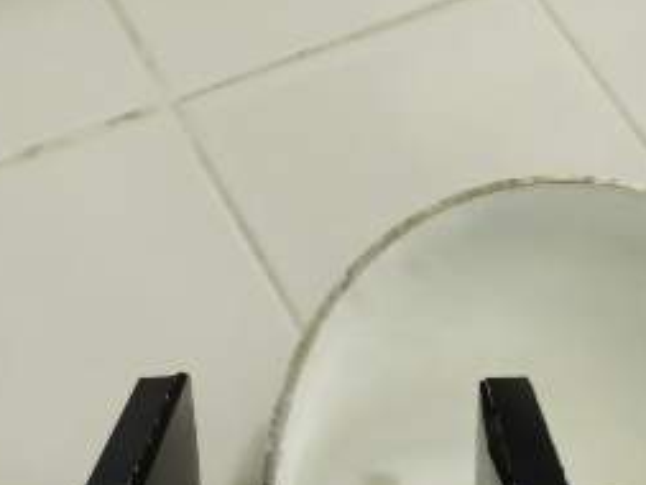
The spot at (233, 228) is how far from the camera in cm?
24.1
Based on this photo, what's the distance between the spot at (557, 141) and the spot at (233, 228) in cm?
9.1
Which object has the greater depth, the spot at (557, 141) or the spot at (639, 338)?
spot at (557, 141)
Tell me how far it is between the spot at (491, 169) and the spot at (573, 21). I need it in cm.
5.9
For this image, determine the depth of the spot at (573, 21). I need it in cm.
28.6
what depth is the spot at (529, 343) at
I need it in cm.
18.5
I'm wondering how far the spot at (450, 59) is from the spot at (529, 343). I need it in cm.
11.2
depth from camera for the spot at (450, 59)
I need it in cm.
27.3
